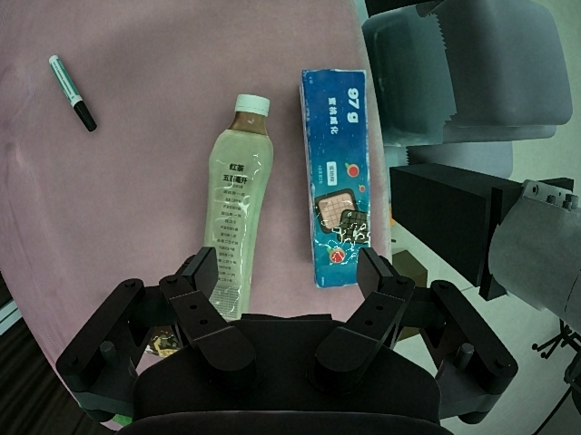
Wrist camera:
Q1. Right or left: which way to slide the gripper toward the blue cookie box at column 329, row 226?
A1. The answer is right.

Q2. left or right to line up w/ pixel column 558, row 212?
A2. Looks like right.

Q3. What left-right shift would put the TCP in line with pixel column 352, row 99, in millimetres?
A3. 57 mm to the right to line up with pixel column 352, row 99.

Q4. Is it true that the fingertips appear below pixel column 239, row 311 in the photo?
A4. No.

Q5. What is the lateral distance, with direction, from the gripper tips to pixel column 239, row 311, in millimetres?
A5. Just about 49 mm to the left.

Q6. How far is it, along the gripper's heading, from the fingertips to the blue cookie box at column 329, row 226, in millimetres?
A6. 93 mm.

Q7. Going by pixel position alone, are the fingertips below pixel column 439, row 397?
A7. No.

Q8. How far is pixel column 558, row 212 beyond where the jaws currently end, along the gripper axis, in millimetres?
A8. 54 mm along the approach axis.

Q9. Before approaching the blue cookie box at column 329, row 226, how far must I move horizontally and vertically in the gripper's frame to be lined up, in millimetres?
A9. Aligning the claw with the blue cookie box at column 329, row 226 in the gripper frame takes 39 mm to the right and 10 mm down.

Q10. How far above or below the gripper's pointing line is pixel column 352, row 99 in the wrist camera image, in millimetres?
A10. I'd say 106 mm up.

